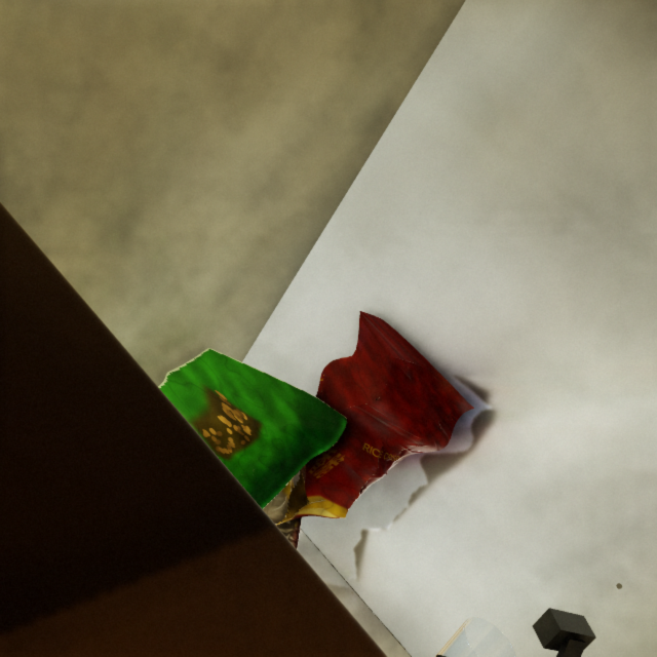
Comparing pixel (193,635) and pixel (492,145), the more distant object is pixel (492,145).
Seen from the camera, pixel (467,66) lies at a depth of 33.7 inches.
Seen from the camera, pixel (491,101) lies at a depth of 33.2 inches.
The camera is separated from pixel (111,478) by 14.9 inches.
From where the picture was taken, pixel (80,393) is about 16.4 inches away.
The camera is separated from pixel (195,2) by 24.4 inches.
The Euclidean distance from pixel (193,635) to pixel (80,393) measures 5.7 inches.
